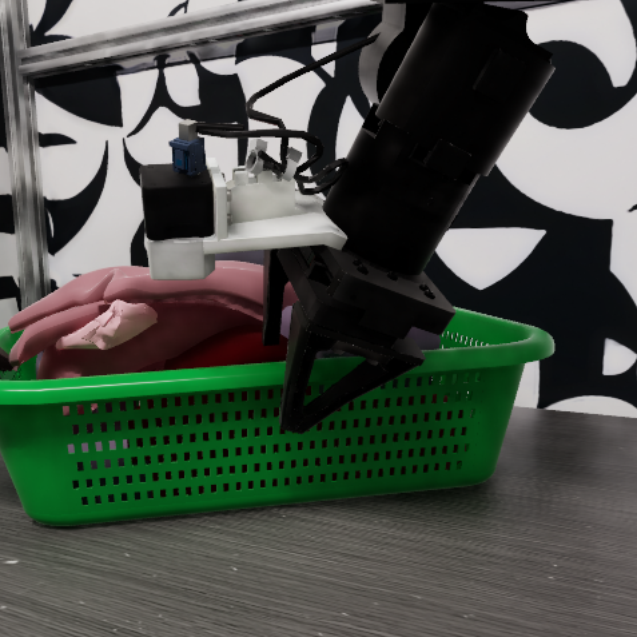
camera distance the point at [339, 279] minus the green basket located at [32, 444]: -0.063m.
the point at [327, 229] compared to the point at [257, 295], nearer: The point at [327, 229].
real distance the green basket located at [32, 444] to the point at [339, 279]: 0.197m.
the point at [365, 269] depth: 0.313m.
